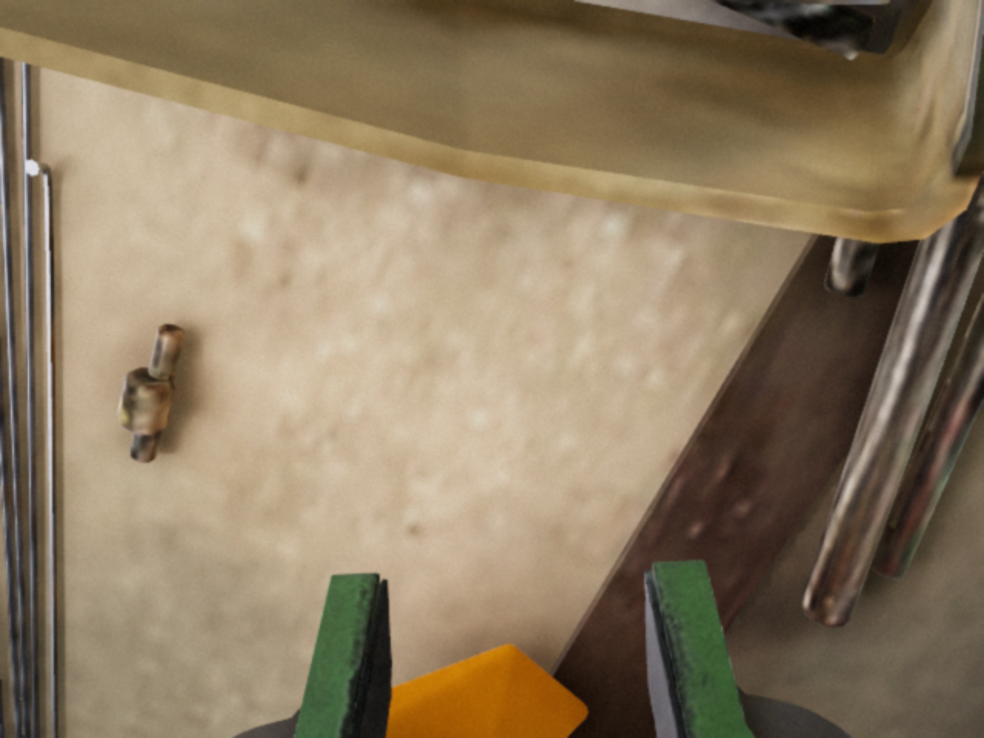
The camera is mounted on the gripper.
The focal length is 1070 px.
Input: How far forward of the tool tip is the thin silvery metal rod at pixel (37, 166), along the tool axis?
a. 51 centimetres b. 25 centimetres c. 12 centimetres d. 104 centimetres
Output: c
Input: Tell me which way, left or right, the TCP should go for the metal rod at pixel (920, 337).
a. left b. right
Output: b
Input: how much do we translate the arm in the plane normal to the approach direction to target the thin silvery metal rod at pixel (37, 166)
a. right 11 centimetres / up 4 centimetres b. left 11 centimetres / down 4 centimetres c. left 11 centimetres / up 4 centimetres d. right 11 centimetres / down 4 centimetres
Output: c
Input: to reach the rusty metal fitting do the jaws go right?
a. No b. Yes
Output: a
Input: Aligning with point (82, 69). Lateral correction? Vertical correction?
a. left 7 centimetres / down 7 centimetres b. right 7 centimetres / up 7 centimetres c. left 7 centimetres / up 7 centimetres d. right 7 centimetres / down 7 centimetres
Output: c
Input: Compare point (577, 188) and point (906, 425): which is nearer the fingertips?
a. point (577, 188) b. point (906, 425)
Output: a
